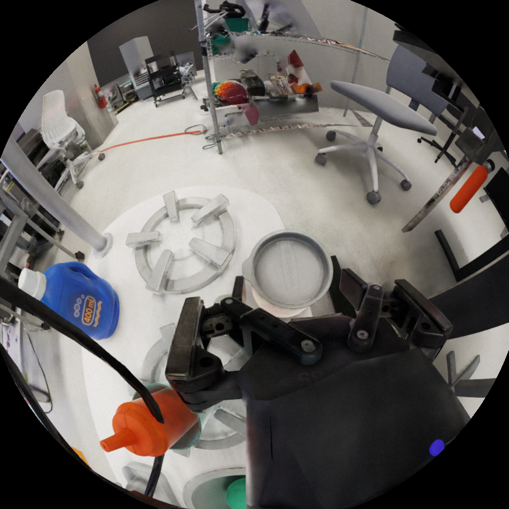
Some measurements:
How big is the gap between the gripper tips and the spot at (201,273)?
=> 91 millimetres
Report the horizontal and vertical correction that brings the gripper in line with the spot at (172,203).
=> left by 138 millimetres, then up by 65 millimetres
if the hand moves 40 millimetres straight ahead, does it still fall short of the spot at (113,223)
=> yes
